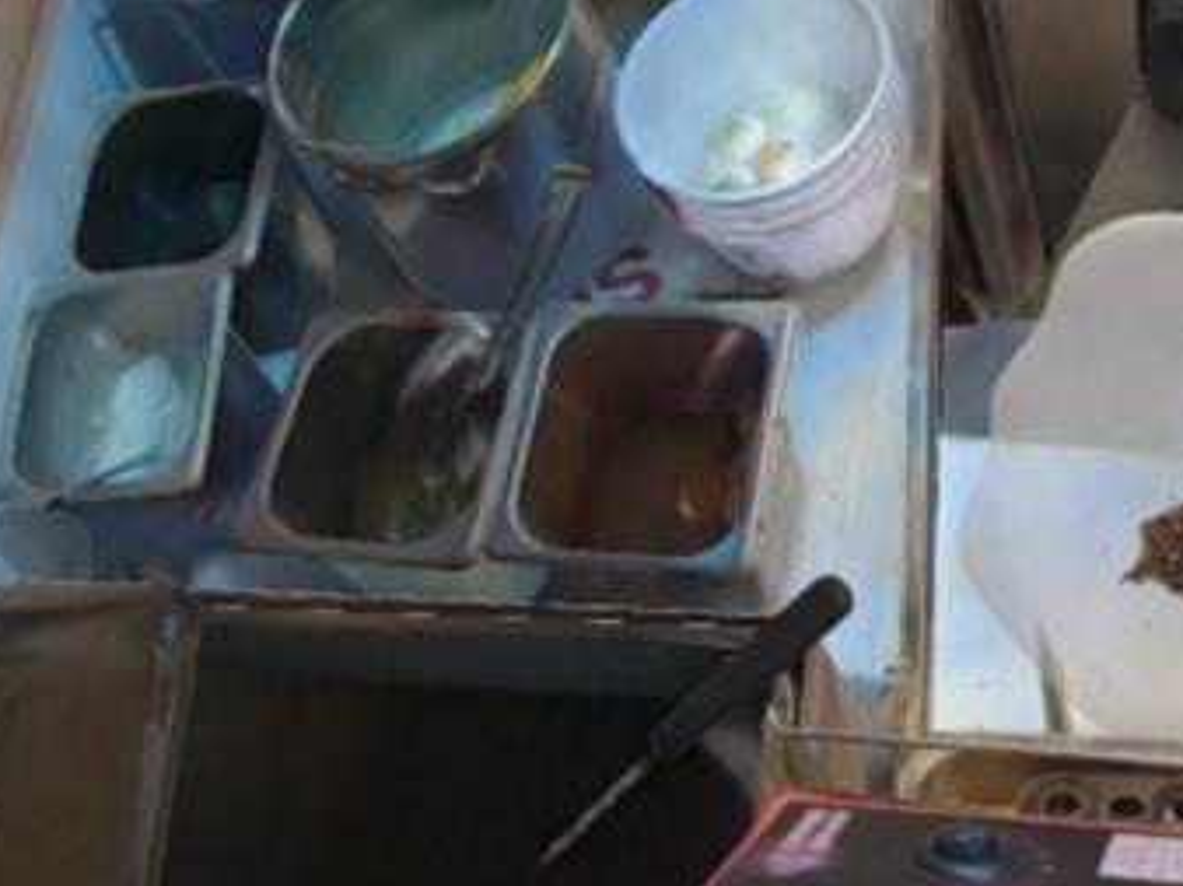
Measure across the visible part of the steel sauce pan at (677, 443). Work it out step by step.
Physical size ≈ 17.8 cm
Edges: (507, 445), (797, 459)
Apparent size = √((797 − 507)² + (459 − 445)²) = 290 px
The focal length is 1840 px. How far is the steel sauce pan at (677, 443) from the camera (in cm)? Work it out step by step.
Depth = focal length × physical size / apparent size = 1840 × 17.8 / 290 = 112.9 cm
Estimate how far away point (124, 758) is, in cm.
106.4
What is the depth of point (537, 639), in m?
0.999
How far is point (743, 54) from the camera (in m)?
1.206
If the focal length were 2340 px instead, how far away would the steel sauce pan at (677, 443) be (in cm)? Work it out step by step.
Depth = focal length × physical size / apparent size = 2340 × 17.8 / 290 = 143.6 cm
